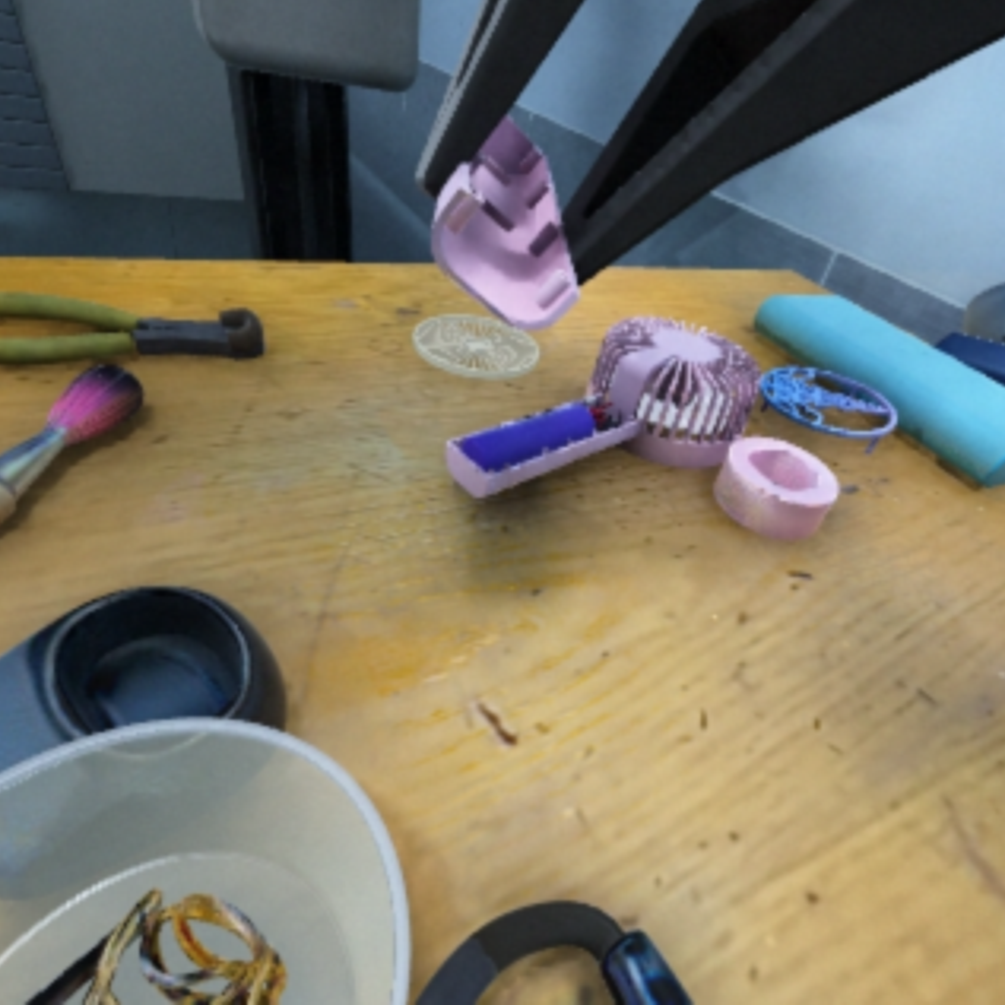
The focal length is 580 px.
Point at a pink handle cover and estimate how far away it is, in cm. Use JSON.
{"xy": [515, 267], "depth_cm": 10.5}
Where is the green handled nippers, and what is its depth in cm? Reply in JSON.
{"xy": [217, 334], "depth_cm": 23.1}
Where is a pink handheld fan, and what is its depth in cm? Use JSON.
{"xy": [686, 363], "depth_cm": 22.9}
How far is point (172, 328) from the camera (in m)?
0.228
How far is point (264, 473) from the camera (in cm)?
18.7
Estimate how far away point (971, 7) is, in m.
0.076
